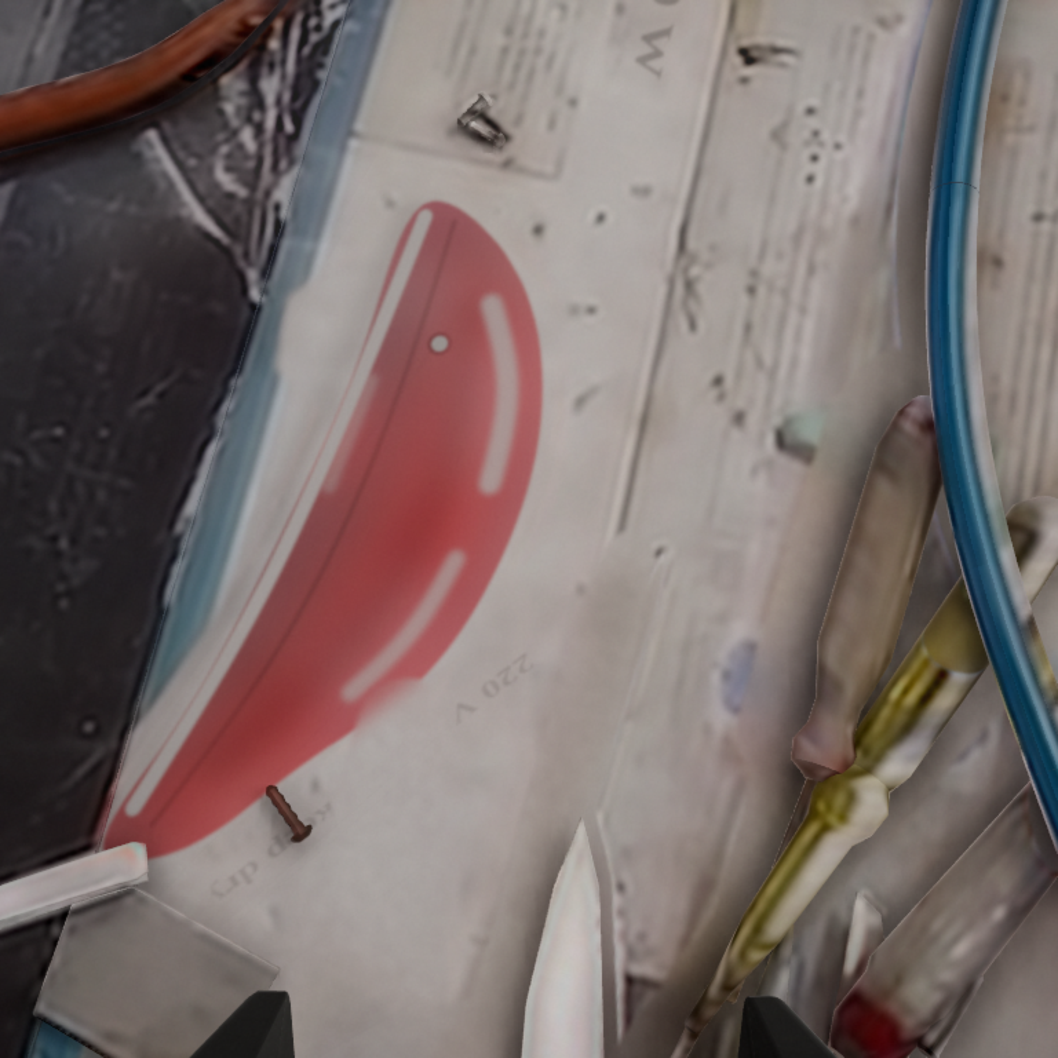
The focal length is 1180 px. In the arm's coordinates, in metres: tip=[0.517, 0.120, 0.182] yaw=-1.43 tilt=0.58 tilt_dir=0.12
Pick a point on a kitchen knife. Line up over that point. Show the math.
Kitchen knife: pixel (576, 942)
Going straight down, the gripper lands at: (507, 893)
Gap right in the picture: about 0.014 m
Gap up in the picture: about -0.009 m
Picture right, in the arm's axes = (cos(yaw), sin(yaw)) = (cos(-1.43), sin(-1.43)) = (0.140, -0.990)
Picture up, in the arm's axes = (-sin(yaw), cos(yaw)) = (0.990, 0.140)
Move = gap right * picture right + gap up * picture up = 0.014 * (0.140, -0.990) + (-0.009) * (0.990, 0.140) = (-0.007, -0.015) m
New position = tip + move = (0.517, 0.120) + (-0.007, -0.015) = (0.510, 0.105) m
Length of the move = sqrt((-0.007)^2 + (-0.015)^2) = 0.017 m
Lined up already (within 0.02 m)? 0.017 < 0.02, so yes
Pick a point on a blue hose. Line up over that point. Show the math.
Blue hose: pixel (1011, 645)
Going straight down, the gripper lands at: (507, 893)
Gap right in the picture: about 0.096 m
Gap up in the picture: about 0.049 m
Picture right, in the arm's axes = (cos(yaw), sin(yaw)) = (cos(-1.43), sin(-1.43)) = (0.140, -0.990)
Picture up, in the arm's axes = (-sin(yaw), cos(yaw)) = (0.990, 0.140)
Move = gap right * picture right + gap up * picture up = 0.096 * (0.140, -0.990) + 0.049 * (0.990, 0.140) = (0.062, -0.088) m
New position = tip + move = (0.517, 0.120) + (0.062, -0.088) = (0.579, 0.032) m
Length of the move = sqrt(0.062^2 + (-0.088)^2) = 0.108 m
Lined up already (within 0.02 m)? 0.108 >= 0.02, so no
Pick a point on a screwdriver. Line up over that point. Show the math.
Screwdriver: pixel (846, 644)
Going straight down, the gripper lands at: (507, 893)
Gap right in the picture: about 0.067 m
Gap up in the picture: about 0.050 m
Picture right, in the arm's axes = (cos(yaw), sin(yaw)) = (cos(-1.43), sin(-1.43)) = (0.140, -0.990)
Picture up, in the arm's axes = (-sin(yaw), cos(yaw)) = (0.990, 0.140)
Move = gap right * picture right + gap up * picture up = 0.067 * (0.140, -0.990) + 0.050 * (0.990, 0.140) = (0.059, -0.059) m
New position = tip + move = (0.517, 0.120) + (0.059, -0.059) = (0.576, 0.061) m
Length of the move = sqrt(0.059^2 + (-0.059)^2) = 0.083 m
Lined up already (within 0.02 m)? 0.083 >= 0.02, so no
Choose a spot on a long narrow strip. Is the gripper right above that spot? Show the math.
Long narrow strip: pixel (21, 905)
Going straight down, the gripper lands at: (507, 893)
Gap right in the picture: about -0.093 m
Gap up in the picture: about -0.002 m
Picture right, in the arm's axes = (cos(yaw), sin(yaw)) = (cos(-1.43), sin(-1.43)) = (0.140, -0.990)
Picture up, in the arm's axes = (-sin(yaw), cos(yaw)) = (0.990, 0.140)
Move = gap right * picture right + gap up * picture up = -0.093 * (0.140, -0.990) + (-0.002) * (0.990, 0.140) = (-0.015, 0.092) m
New position = tip + move = (0.517, 0.120) + (-0.015, 0.092) = (0.502, 0.212) m
Length of the move = sqrt((-0.015)^2 + 0.092^2) = 0.093 m
Lined up (within 0.02 m)? 0.093 >= 0.02, so no
